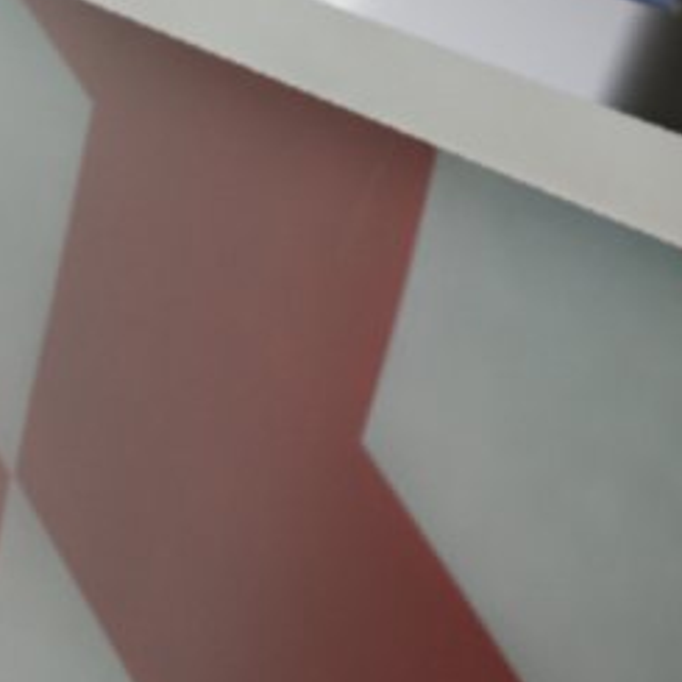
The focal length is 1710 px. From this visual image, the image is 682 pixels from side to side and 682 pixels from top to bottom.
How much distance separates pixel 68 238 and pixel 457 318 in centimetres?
5.2

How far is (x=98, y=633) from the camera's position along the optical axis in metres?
0.188

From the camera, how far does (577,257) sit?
144 millimetres

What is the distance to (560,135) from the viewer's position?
0.379 ft

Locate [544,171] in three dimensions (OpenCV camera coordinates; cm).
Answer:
(1.4, -1.2, 12.0)

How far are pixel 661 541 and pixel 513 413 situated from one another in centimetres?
1.7

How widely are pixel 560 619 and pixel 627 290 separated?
0.029m

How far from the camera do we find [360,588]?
6.42 inches

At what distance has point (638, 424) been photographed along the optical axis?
0.142 meters

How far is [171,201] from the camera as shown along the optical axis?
175 mm

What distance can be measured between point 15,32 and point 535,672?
0.296ft

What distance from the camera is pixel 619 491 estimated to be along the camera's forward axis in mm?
143

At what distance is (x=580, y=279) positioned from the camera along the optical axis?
14.4 centimetres

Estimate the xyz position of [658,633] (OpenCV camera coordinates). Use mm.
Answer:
(26, 24, 142)

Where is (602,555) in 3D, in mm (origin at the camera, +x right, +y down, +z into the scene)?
(22, 18, 145)

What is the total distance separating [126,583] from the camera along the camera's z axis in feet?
0.604
